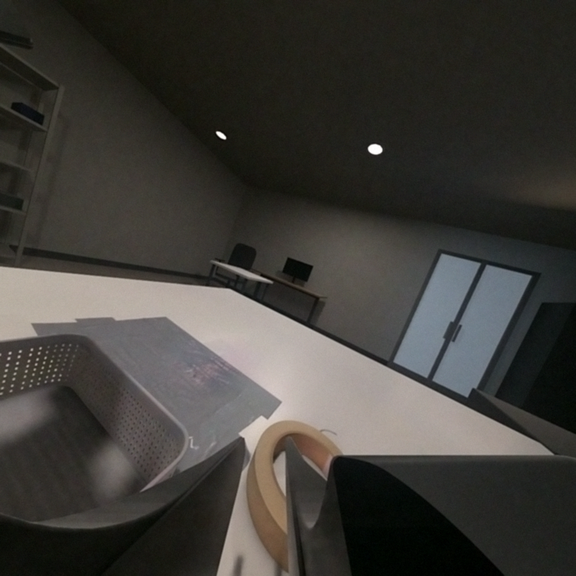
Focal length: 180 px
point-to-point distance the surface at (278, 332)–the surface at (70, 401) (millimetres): 463
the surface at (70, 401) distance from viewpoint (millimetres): 180
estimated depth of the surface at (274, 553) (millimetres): 133
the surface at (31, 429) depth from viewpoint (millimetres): 150
